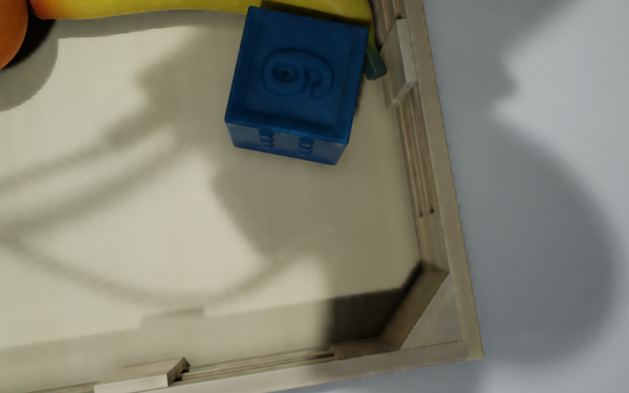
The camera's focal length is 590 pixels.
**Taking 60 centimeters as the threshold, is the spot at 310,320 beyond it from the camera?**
No.

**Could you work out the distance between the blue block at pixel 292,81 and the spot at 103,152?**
Roughly 11.0 centimeters.

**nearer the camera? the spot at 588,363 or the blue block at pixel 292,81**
The blue block at pixel 292,81.

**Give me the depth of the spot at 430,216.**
Roughly 27.5 centimeters.

